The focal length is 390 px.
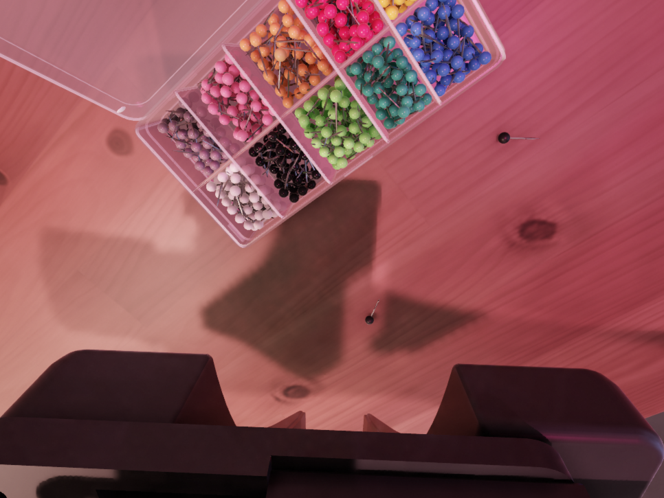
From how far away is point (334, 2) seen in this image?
13.4 cm

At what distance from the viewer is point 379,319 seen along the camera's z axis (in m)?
0.20

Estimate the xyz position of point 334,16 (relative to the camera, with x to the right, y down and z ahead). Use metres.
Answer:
(0.001, -0.079, 0.132)

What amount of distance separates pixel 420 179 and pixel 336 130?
43mm

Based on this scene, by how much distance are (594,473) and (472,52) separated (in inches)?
5.22

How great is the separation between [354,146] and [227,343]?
13.3cm

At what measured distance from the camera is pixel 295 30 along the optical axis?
138mm

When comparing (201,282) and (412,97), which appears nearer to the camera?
(412,97)

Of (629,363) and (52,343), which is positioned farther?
(52,343)

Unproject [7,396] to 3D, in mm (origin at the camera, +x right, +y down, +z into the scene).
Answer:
(-215, 98, 262)

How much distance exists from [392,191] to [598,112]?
0.274ft

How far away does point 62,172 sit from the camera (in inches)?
7.28

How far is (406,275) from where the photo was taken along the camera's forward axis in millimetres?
190

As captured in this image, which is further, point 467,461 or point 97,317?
point 97,317

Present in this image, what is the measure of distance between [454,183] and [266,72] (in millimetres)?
88

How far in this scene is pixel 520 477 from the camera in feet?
0.12

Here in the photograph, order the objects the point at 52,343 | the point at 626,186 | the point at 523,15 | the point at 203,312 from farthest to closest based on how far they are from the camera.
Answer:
the point at 52,343
the point at 203,312
the point at 626,186
the point at 523,15

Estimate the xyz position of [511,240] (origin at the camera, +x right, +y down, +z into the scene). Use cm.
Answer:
(8.1, -0.4, 17.6)

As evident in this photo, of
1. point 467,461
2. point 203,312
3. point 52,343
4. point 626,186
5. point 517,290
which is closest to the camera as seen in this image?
point 467,461

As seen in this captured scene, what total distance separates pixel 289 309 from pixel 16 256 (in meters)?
0.15

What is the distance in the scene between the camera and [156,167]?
179mm

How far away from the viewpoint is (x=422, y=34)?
0.439 ft

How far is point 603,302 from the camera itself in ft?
0.61
